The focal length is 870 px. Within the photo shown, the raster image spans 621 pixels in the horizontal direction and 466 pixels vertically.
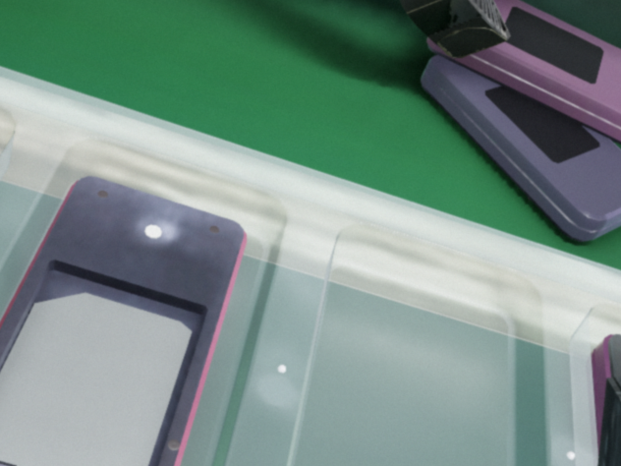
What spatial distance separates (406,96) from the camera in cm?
40.0

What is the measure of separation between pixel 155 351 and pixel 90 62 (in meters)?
0.167

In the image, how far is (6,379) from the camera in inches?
8.41

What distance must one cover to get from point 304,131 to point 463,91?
0.249ft

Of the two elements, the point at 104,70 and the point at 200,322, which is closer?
the point at 200,322

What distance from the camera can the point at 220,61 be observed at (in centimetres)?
37.9

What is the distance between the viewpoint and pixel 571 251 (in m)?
0.362

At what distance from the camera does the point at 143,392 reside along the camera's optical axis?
0.222m

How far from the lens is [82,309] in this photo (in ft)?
0.763

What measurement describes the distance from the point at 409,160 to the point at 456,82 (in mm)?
46

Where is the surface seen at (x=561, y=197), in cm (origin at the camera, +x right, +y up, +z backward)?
(10.3, 1.5, -35.8)

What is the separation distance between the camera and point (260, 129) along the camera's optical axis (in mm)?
358

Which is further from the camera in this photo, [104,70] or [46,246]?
[104,70]

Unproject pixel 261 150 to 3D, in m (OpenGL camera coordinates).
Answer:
(-0.019, 0.033, -0.349)

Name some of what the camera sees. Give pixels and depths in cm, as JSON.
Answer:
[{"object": "phone housing", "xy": [582, 203], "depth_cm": 35.5}]

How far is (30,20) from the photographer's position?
1.189 ft

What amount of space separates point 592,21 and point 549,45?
11.6cm
